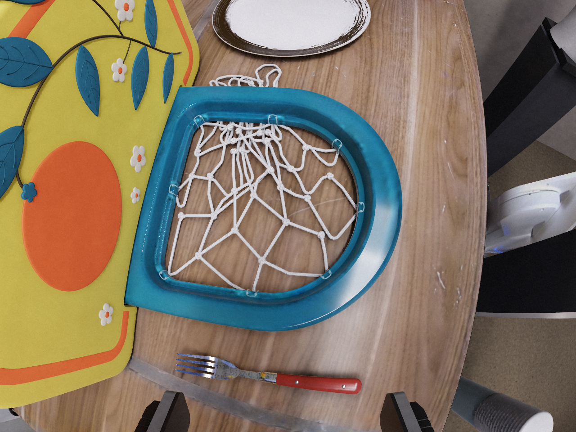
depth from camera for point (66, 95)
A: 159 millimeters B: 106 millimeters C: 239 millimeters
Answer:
A
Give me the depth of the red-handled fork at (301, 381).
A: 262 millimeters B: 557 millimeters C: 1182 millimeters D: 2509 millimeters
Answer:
A
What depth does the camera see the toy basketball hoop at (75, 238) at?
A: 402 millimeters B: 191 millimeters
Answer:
B
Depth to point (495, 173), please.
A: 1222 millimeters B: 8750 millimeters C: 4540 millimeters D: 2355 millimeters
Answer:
A
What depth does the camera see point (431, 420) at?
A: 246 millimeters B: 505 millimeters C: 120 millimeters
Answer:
A
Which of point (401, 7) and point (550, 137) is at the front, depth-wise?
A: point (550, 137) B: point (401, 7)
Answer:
B
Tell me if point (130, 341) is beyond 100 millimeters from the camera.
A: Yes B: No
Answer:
A
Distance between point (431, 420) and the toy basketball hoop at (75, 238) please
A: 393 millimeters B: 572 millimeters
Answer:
A
